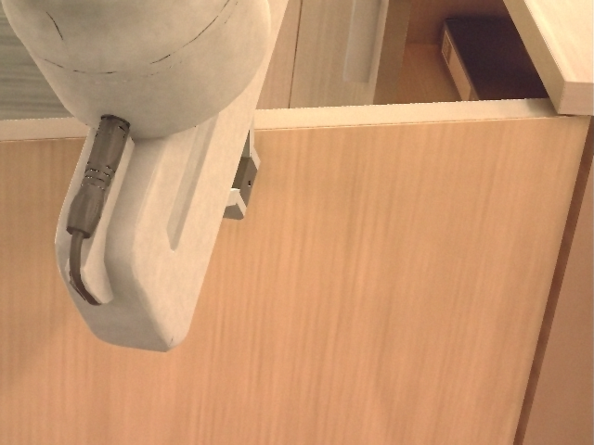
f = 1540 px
viewer distance to the spot at pixel (109, 248)	55 cm.
the spot at pixel (109, 248) / the spot at pixel (380, 103) distance	70 cm.
depth to the spot at pixel (382, 311)	78 cm.
